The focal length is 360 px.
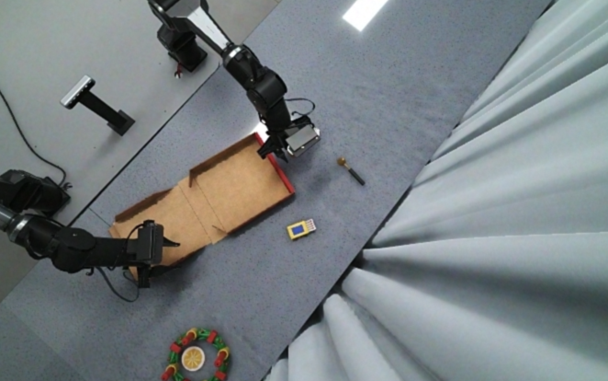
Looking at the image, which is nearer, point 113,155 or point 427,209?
point 427,209

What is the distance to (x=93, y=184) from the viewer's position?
1035mm

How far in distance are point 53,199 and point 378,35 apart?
1.012 metres

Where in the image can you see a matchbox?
(297, 229)

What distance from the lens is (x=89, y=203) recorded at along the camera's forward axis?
1.033 meters

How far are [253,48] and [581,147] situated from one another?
0.841 m

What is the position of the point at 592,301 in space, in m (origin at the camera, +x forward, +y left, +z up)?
(0.266, -0.207, -0.079)

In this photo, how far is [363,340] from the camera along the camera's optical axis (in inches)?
21.32

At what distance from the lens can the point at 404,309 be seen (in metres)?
0.480

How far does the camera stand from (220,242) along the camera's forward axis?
93.0 cm

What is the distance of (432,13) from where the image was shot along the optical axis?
105.0 centimetres

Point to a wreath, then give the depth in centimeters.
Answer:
[174, 358], 86.7 centimeters

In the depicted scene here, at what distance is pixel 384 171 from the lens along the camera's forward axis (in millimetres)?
976

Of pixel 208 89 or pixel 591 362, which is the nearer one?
pixel 591 362

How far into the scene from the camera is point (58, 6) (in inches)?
43.56

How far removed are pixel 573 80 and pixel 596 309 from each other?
416mm

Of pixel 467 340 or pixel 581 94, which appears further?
pixel 581 94

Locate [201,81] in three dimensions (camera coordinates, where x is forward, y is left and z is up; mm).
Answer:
(1094, 314, 334)

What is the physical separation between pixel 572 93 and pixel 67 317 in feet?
3.632
